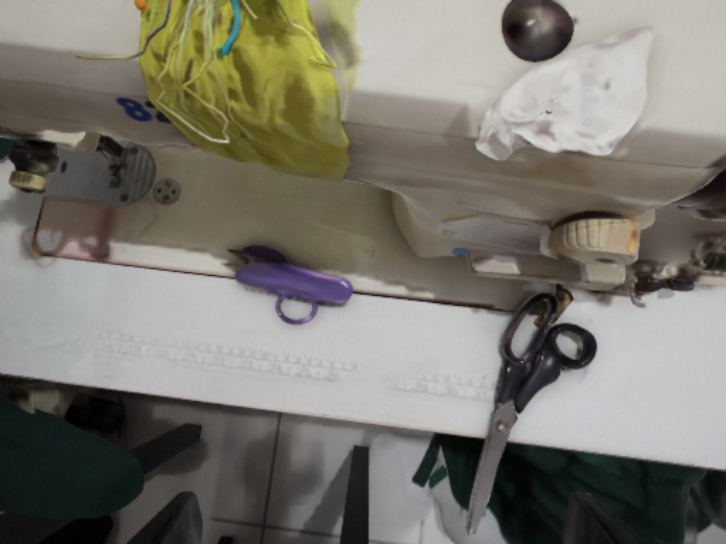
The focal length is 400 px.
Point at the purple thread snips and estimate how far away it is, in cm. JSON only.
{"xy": [275, 267], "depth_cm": 35.8}
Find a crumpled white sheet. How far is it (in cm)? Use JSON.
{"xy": [589, 94], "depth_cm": 15.3}
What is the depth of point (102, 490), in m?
0.422
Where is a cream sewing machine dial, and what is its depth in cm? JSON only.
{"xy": [594, 248], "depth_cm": 22.2}
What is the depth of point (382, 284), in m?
0.370
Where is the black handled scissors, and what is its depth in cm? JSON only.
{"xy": [549, 354], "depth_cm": 34.6}
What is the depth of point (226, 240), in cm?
37.8
